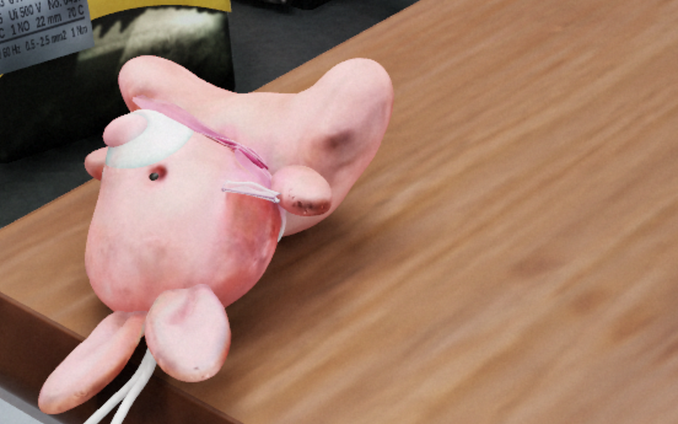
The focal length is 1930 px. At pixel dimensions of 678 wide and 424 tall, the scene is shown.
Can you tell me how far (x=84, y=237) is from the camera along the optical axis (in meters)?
0.383

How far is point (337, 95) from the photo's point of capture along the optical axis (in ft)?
1.185

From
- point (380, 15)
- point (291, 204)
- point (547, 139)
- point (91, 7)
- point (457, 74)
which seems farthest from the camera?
point (380, 15)

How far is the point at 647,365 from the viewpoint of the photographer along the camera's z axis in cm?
34.2

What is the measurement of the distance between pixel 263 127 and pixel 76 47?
0.144m

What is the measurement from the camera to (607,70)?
437 mm

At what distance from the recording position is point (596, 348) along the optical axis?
0.347 metres

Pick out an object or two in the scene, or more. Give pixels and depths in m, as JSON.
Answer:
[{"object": "pink plush bunny", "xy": [258, 154], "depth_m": 0.358}]

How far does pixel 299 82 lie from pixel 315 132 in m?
0.076

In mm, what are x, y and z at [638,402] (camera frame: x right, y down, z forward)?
(52, 33, 333)

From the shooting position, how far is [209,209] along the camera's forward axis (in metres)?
0.343

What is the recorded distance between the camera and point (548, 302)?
35.9 cm

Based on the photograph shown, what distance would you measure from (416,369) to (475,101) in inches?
3.94

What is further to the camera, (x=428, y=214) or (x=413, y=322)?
(x=428, y=214)

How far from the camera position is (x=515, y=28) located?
45.6 centimetres

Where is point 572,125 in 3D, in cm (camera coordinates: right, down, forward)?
(5.0, -1.8, 41.6)

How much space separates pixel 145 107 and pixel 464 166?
0.238 feet

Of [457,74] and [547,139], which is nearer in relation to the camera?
[547,139]
